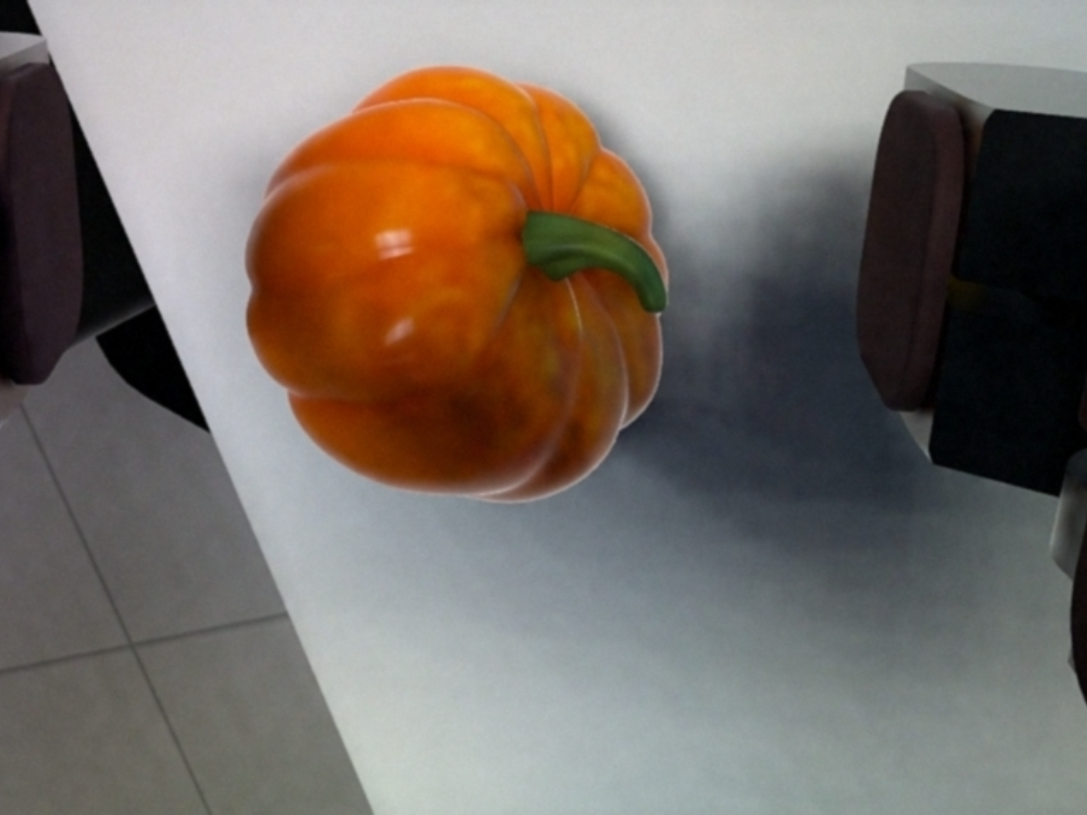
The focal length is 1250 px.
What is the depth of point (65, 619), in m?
1.354
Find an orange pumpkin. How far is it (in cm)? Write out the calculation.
Pixel: (423, 249)
Opposite edges: (340, 119), (589, 473)
Span in pixels = √((589 − 340)² + (473 − 119)²) = 433 px
Real span ≈ 7.5 cm
Distance from the camera = focal length × real span / span in pixels = 1250 × 7.5 / 433 = 21.7 cm
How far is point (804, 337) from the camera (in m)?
0.266
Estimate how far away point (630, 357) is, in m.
0.229
